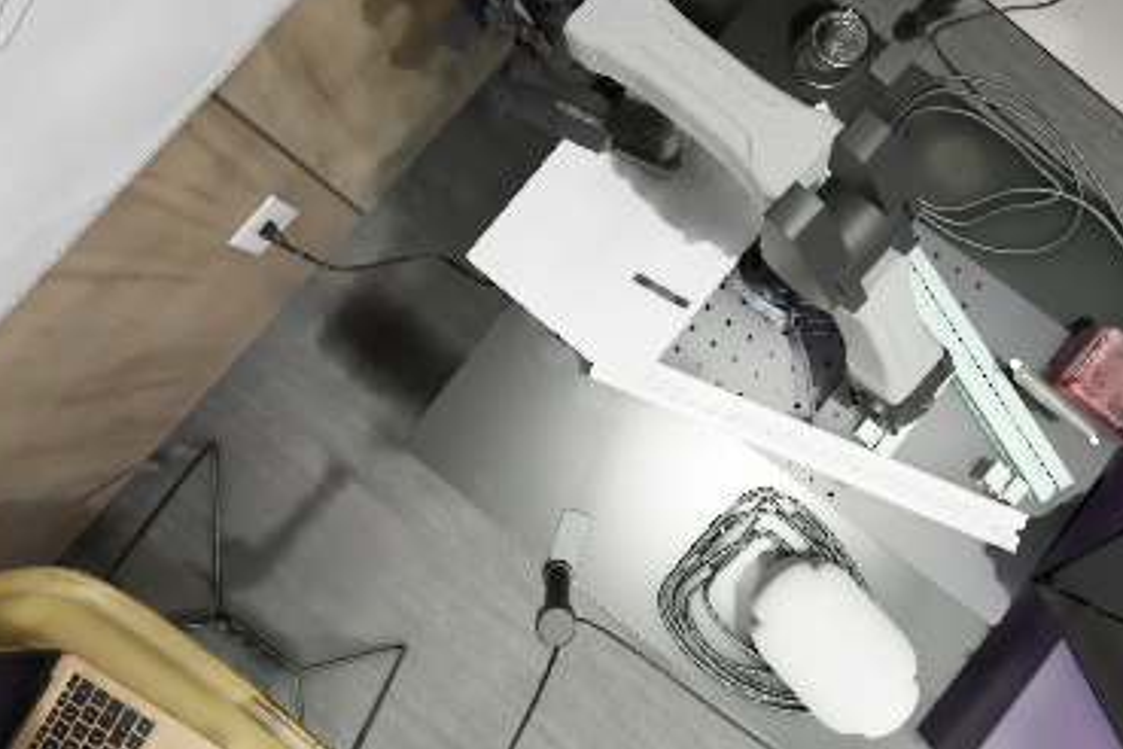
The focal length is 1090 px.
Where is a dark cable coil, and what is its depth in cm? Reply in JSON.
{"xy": [750, 689], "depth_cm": 103.3}
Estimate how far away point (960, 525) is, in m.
1.015
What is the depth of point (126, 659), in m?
1.151
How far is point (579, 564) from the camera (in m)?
1.054
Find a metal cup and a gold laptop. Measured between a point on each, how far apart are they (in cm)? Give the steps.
Metal cup: pixel (835, 44), depth ≈ 103.4 cm
Gold laptop: pixel (38, 747), depth ≈ 112.9 cm
Difference in the image plane ≈ 107.7 cm
Depth difference = 112.9 − 103.4 = 9.5 cm
Distance = √(difference in the image plane² + depth difference²) = √(107.7² + 9.5²) = 108.1 cm
